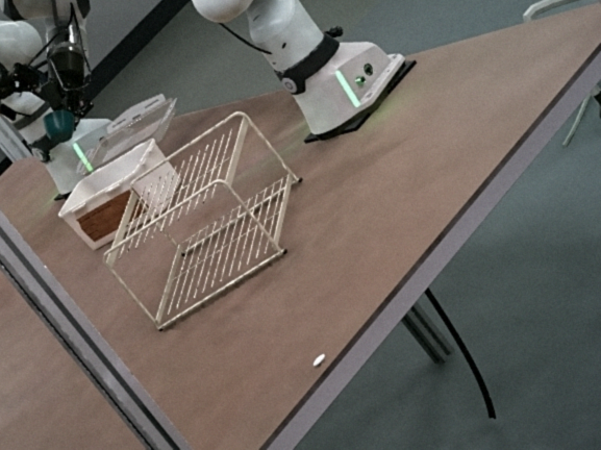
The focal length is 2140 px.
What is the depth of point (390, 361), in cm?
487.0
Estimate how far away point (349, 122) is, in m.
3.931
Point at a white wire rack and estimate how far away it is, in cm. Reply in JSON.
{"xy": [280, 219], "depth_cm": 371.4}
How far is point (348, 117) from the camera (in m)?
3.927
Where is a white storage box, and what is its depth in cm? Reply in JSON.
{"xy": [114, 156], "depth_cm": 443.0}
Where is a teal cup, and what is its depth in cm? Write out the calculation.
Pixel: (60, 123)
Edges: (58, 110), (58, 142)
Size in pixels = 142 - 110 = 32 px
True size ≈ 6.7 cm
Depth = focal length × true size / size in pixels = 2140 × 6.7 / 32 = 448.1 cm
